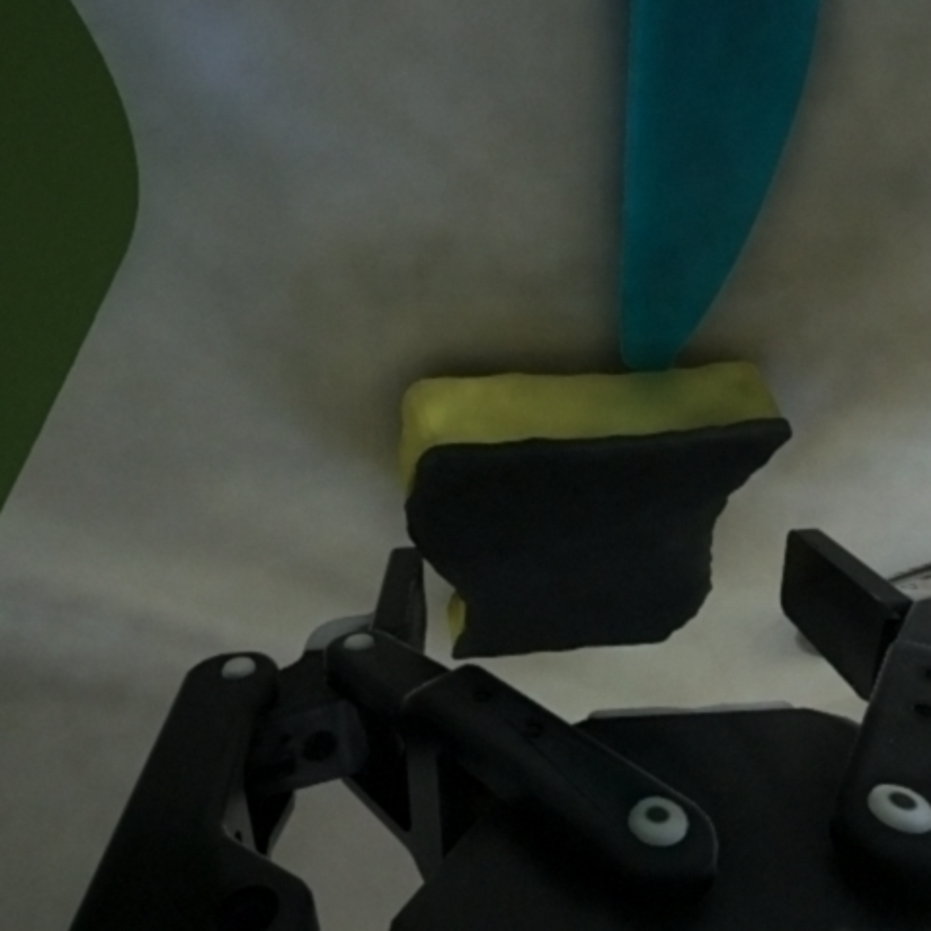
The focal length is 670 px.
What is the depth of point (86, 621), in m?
0.20
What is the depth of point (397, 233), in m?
0.10
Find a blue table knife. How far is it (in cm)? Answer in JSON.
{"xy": [740, 24], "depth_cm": 7.9}
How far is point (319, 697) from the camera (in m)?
0.11
